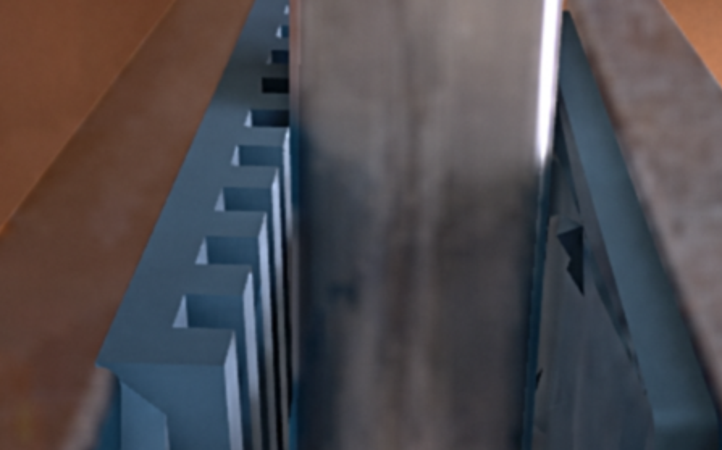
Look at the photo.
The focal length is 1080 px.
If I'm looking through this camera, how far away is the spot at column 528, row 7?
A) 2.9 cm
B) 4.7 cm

B

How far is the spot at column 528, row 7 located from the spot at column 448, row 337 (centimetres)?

1.6 cm.

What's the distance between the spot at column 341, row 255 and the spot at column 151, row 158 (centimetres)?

1.0 cm.

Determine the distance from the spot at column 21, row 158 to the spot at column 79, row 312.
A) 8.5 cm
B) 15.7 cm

A

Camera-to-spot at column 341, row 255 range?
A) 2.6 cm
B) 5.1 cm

B

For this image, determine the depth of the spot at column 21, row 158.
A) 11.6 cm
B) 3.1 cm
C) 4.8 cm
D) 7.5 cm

A

